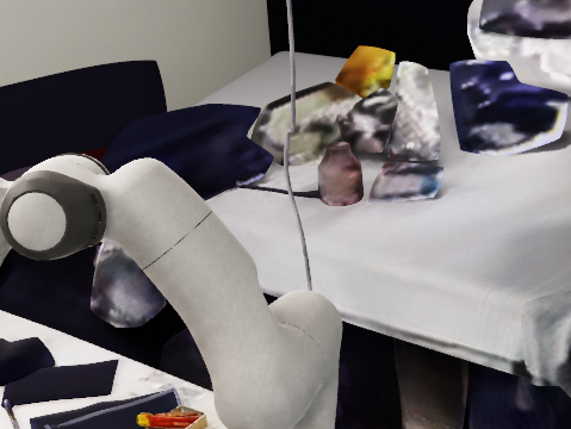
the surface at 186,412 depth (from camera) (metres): 2.08
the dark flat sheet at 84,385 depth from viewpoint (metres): 2.24
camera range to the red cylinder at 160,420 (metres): 2.05
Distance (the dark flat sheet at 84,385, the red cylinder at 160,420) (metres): 0.25
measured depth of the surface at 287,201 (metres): 2.95
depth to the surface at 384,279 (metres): 2.59
